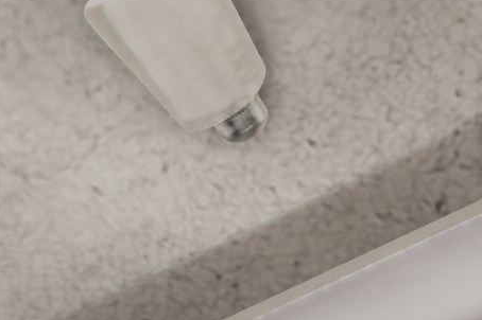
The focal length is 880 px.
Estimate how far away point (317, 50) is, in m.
0.36
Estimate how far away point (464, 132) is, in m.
0.38
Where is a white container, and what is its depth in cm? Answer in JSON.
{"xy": [166, 15], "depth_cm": 30.3}
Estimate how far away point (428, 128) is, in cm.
38.2
